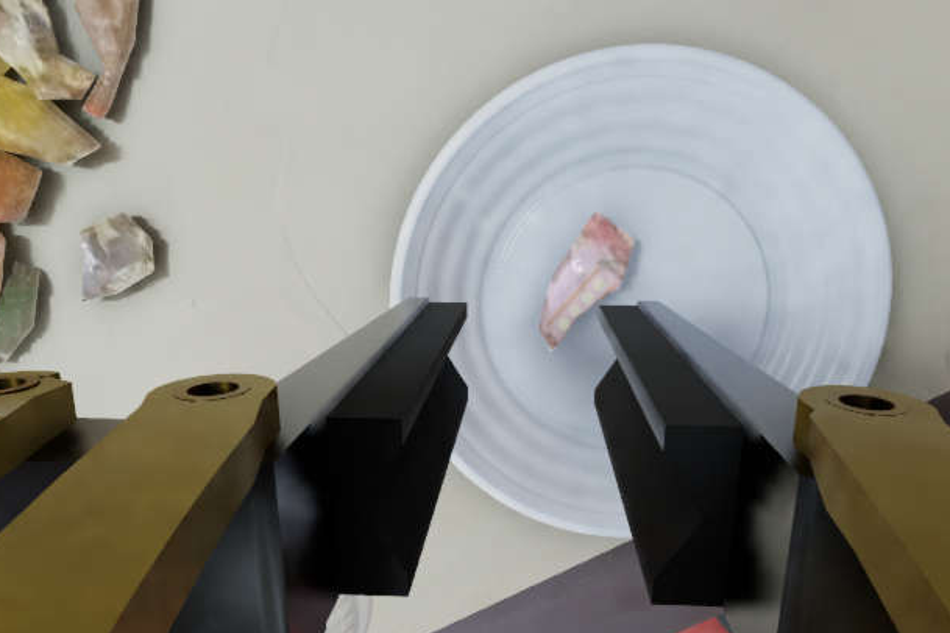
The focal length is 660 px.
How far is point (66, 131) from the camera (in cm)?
16.5
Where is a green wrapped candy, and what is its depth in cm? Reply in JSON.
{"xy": [16, 312], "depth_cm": 18.1}
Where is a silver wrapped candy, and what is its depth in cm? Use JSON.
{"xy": [108, 273], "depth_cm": 17.7}
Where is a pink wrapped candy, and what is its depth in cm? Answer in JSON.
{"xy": [593, 248], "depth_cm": 16.8}
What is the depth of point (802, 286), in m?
0.175
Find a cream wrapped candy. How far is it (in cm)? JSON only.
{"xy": [35, 36], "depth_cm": 16.0}
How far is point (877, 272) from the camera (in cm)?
16.5
